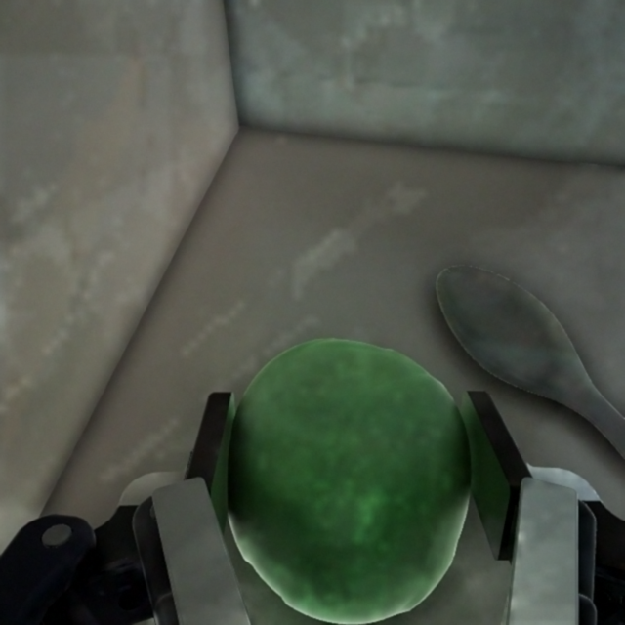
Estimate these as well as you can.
Jaw opening for the round green toy at [338, 511]?
~2.3 inches
I want to know how far the grey utensil is from the camera.
~8.2 inches
Estimate how far from the lens the round green toy at [338, 511] is.
~4.7 inches
